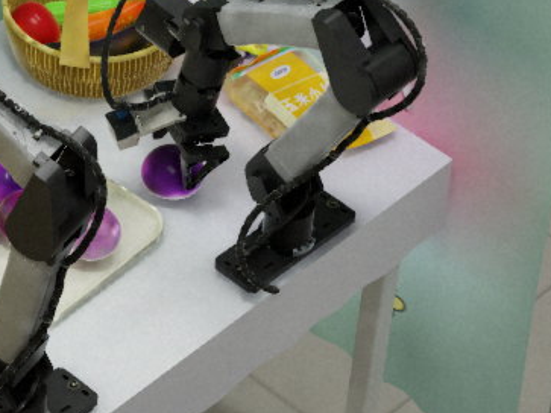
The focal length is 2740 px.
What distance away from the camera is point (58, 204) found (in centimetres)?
287.3

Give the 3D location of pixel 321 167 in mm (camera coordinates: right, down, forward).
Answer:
(55, -47, 3318)

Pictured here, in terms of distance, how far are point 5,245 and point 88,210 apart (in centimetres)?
50.8

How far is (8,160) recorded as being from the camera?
9.459ft

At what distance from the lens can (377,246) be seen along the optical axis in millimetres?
3569

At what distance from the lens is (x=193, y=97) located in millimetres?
3396

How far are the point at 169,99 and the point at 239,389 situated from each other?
0.988 meters

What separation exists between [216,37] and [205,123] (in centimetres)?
15.9

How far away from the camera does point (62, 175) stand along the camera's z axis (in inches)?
112.66

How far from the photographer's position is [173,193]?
348.2 centimetres

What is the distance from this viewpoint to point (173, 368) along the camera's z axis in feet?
10.861

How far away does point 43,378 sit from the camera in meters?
3.157

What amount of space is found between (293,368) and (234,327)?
967 mm

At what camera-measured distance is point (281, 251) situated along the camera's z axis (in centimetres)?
343.0

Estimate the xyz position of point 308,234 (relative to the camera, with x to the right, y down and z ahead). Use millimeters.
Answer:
(42, 35, 3435)

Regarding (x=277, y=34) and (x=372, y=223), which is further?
(x=372, y=223)

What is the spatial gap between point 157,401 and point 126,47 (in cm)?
57.2

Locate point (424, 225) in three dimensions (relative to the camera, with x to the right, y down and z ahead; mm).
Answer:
(198, 25, 3648)

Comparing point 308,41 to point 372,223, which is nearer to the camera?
point 308,41

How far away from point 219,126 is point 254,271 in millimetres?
186
